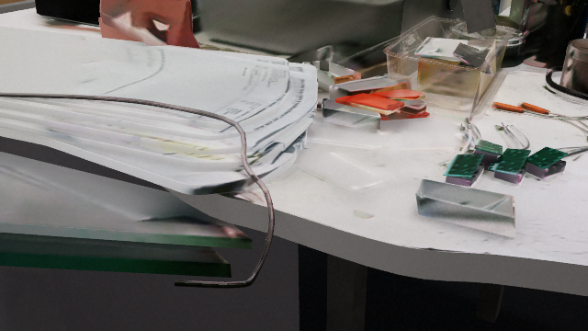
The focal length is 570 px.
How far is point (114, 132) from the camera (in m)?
0.516
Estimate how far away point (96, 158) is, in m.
0.512
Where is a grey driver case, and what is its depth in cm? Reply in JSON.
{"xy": [443, 195], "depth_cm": 44.5}
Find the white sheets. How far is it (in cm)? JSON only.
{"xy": [166, 129], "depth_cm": 50.8}
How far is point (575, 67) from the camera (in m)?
0.633
